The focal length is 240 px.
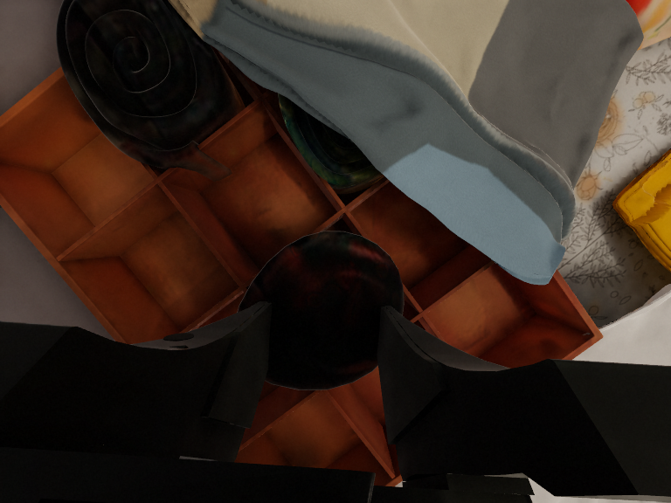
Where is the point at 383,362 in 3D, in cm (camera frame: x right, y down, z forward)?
(2.4, 5.5, 11.7)

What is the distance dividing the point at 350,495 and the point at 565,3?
29.2 cm

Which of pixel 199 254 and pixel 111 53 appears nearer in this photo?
pixel 111 53

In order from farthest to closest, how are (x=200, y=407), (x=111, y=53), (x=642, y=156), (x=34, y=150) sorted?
(x=642, y=156) > (x=34, y=150) > (x=111, y=53) > (x=200, y=407)

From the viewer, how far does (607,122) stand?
0.199 meters

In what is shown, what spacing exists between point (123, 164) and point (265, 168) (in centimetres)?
11.3

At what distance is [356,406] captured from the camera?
185 millimetres

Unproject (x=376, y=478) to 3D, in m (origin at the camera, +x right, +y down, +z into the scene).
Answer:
(0.029, 0.164, 0.172)

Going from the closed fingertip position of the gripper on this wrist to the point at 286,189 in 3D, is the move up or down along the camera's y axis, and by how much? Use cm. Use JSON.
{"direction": "up", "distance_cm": 7.5}

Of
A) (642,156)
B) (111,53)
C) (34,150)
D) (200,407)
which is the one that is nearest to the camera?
(200,407)

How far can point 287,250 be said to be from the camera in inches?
4.70

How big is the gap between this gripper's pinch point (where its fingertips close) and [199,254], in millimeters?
124

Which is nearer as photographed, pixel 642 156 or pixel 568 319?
pixel 568 319

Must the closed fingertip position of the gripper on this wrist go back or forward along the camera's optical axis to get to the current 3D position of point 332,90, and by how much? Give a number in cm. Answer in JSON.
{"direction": "back", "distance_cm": 2.5}

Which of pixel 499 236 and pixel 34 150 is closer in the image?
pixel 499 236

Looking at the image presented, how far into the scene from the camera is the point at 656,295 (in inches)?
6.62

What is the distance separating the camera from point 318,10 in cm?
11.7

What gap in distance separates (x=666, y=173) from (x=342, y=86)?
0.279 metres

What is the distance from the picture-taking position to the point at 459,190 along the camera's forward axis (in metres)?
0.131

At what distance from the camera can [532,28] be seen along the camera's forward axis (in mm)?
172

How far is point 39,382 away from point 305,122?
0.138 metres

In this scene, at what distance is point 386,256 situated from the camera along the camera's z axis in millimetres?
130

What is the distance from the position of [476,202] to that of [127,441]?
160mm

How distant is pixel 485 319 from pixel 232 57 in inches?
9.93

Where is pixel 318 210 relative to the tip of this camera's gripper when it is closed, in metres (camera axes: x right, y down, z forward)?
(-0.011, -0.058, 0.055)

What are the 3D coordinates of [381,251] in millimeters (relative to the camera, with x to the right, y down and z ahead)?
(25, 0, 129)

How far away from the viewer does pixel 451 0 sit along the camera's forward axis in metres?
0.167
